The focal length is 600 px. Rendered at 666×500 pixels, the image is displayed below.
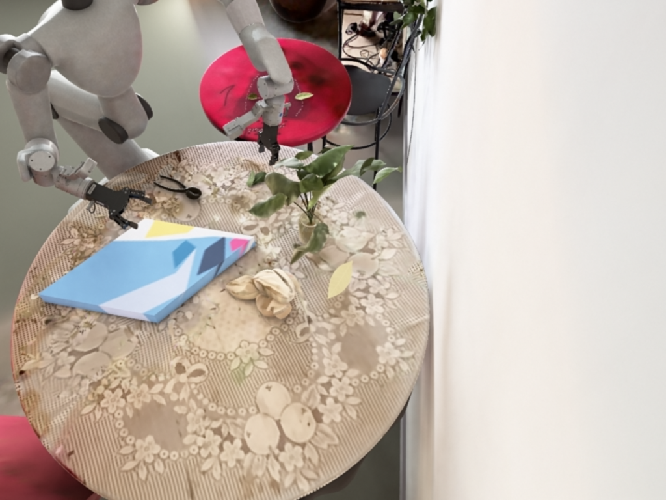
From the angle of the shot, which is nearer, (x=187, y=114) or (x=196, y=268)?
(x=196, y=268)

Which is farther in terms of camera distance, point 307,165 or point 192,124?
point 192,124

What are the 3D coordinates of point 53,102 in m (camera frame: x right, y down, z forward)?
(-0.964, -0.507, 2.071)

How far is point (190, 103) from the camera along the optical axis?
320.2 centimetres

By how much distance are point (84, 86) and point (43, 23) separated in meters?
0.192

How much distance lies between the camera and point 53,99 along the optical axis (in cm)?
206.3

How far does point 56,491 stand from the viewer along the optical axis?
4.809ft

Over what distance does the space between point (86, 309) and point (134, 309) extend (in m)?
0.156

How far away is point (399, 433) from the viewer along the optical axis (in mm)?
2281

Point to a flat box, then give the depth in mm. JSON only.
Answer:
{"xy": [173, 275], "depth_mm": 1657}

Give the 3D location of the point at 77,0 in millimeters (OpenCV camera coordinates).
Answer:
(-668, -649, 1571)

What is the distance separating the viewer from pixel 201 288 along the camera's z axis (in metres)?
1.684

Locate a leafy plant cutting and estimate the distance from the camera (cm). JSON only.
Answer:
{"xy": [327, 169], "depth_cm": 150.1}

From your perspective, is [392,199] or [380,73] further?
[392,199]

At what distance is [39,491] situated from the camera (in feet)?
4.782

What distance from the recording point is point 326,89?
2.106 m

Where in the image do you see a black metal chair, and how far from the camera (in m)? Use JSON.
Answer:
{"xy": [372, 94], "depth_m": 2.527}

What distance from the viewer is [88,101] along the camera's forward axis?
1.980m

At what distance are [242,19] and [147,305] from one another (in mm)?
809

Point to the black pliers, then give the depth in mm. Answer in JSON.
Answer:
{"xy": [189, 193], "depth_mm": 1832}

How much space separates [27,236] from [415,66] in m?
1.927

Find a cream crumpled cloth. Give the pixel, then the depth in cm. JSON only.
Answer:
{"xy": [270, 284], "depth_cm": 161.2}
